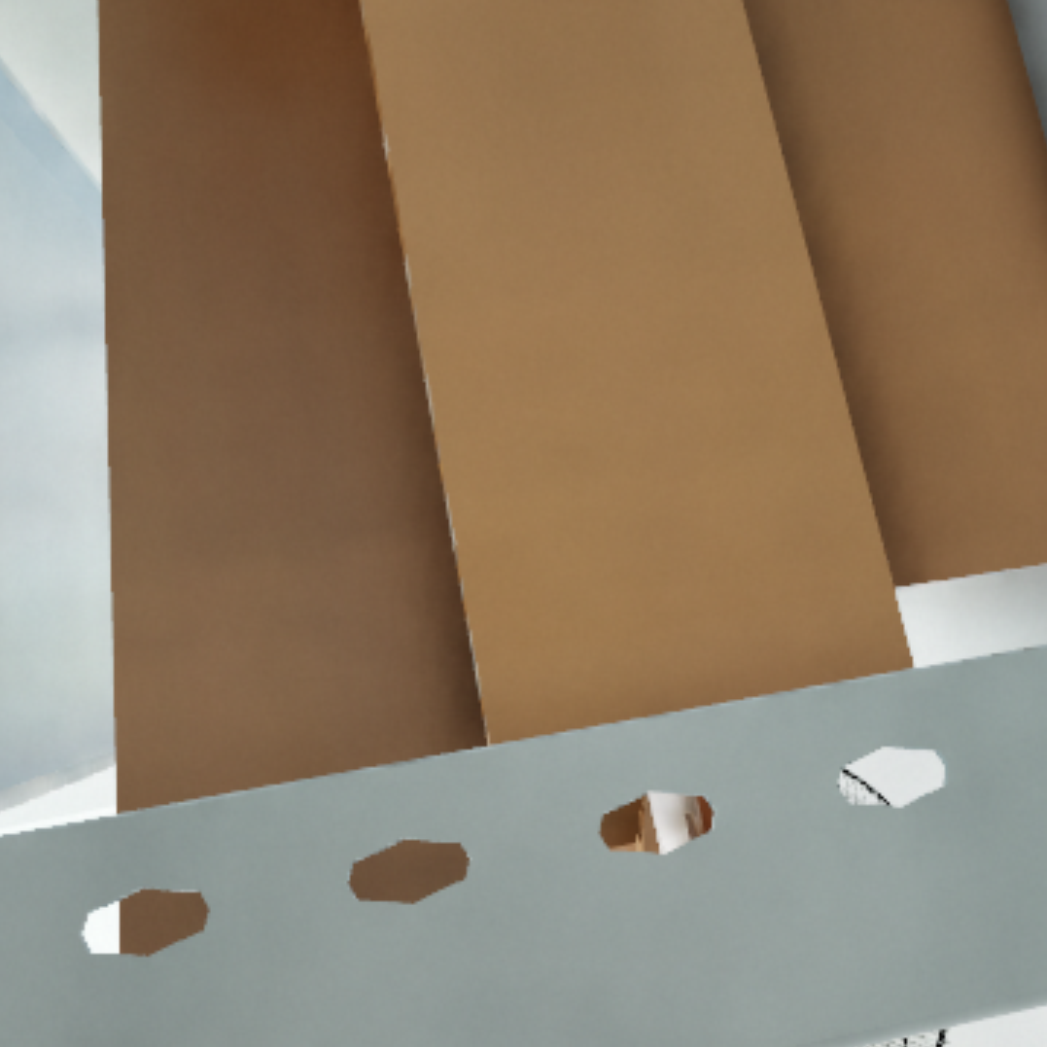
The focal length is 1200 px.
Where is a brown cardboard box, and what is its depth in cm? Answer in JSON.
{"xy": [590, 374], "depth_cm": 18.7}
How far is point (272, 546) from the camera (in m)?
0.206
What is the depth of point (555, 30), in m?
0.204
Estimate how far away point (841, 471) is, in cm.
18.6
